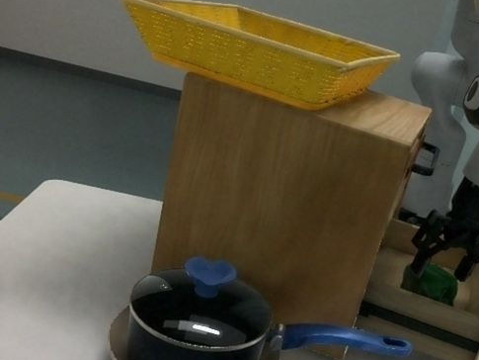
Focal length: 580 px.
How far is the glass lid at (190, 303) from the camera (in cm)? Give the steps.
Actual size ≈ 17.0 cm
Edges: (129, 303), (268, 303)
Size in the image = 268 − 129 = 139 px
Distance from the camera = focal length × actual size / size in the image = 580 × 17.0 / 139 = 70.9 cm
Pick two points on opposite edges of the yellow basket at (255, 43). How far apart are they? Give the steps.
Actual size ≈ 35.8 cm
Edges: (130, 14), (368, 86)
Size in the image = √((368 − 130)² + (86 − 14)²) = 249 px
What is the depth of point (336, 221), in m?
0.765
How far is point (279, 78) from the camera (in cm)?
72.5
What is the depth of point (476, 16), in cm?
120.6
